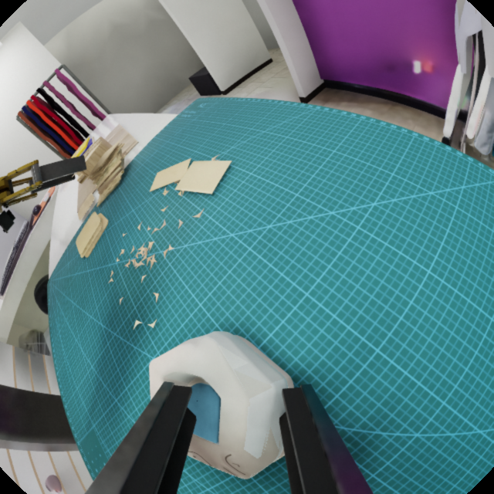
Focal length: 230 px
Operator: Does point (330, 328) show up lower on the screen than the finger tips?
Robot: No
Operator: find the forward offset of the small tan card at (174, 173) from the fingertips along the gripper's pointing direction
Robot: 16.7 cm
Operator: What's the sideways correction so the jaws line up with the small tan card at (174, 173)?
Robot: Left: 7.8 cm
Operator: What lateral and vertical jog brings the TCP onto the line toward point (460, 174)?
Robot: Right: 15.2 cm, then up: 11.5 cm
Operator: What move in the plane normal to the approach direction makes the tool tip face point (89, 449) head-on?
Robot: Left: 15.7 cm, then down: 14.3 cm
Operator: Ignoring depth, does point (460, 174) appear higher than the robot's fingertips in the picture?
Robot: Yes
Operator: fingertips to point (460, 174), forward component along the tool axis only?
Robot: 3.0 cm
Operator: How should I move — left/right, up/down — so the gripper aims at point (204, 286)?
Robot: Left: 2.5 cm, then up: 3.5 cm
